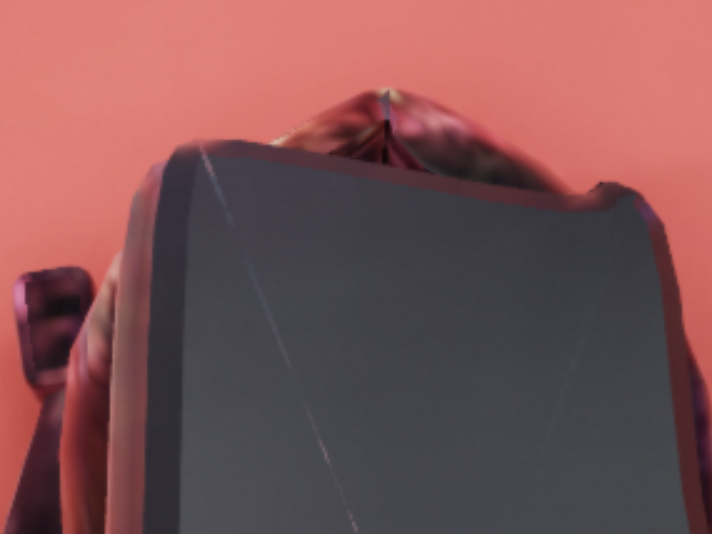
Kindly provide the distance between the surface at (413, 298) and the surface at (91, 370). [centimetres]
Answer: From the surface at (413, 298) to the surface at (91, 370) it is 3.3 cm.
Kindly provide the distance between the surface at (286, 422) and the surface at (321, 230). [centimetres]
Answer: From the surface at (286, 422) to the surface at (321, 230) it is 1.4 cm.
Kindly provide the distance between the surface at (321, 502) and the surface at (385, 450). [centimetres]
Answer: From the surface at (321, 502) to the surface at (385, 450) it is 0.6 cm.
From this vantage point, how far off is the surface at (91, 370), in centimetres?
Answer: The picture puts the surface at (91, 370) at a depth of 13.9 cm.
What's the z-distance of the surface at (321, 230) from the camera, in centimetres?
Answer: The surface at (321, 230) appears at a camera distance of 11.9 cm.
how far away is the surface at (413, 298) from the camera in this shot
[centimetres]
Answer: From the lens, the surface at (413, 298) is about 11.8 cm away.
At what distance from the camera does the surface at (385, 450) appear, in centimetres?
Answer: The scene depth at the surface at (385, 450) is 11.4 cm.
